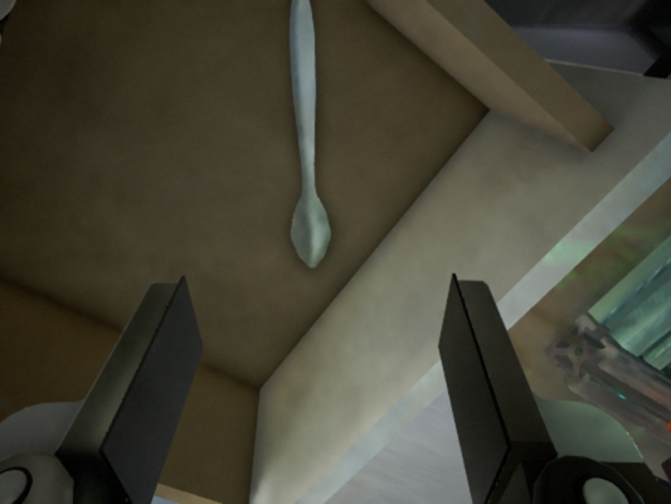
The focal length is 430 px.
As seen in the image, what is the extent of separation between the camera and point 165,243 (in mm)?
271

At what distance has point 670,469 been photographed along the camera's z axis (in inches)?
10.45

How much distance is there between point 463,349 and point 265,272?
220 millimetres

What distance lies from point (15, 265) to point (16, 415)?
25.7 centimetres

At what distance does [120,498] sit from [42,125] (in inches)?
9.25

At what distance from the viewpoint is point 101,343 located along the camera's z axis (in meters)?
0.281

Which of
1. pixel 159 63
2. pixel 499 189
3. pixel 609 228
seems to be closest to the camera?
pixel 609 228

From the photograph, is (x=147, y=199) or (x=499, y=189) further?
(x=147, y=199)

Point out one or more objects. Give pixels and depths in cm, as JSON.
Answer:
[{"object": "thin utensil", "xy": [312, 243], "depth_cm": 27.2}]

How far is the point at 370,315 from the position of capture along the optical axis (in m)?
0.245

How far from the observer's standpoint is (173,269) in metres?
0.280

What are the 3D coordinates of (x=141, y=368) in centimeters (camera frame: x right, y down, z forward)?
(-3.1, 1.9, 6.9)

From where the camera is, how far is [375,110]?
0.795 feet

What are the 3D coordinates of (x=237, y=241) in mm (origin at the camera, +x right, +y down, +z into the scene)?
(-63, -7, 274)

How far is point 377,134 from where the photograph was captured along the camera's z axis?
9.79 inches

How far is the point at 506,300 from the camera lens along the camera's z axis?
0.541 feet

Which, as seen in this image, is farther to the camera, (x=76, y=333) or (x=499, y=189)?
(x=76, y=333)

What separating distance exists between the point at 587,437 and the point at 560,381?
0.293 m
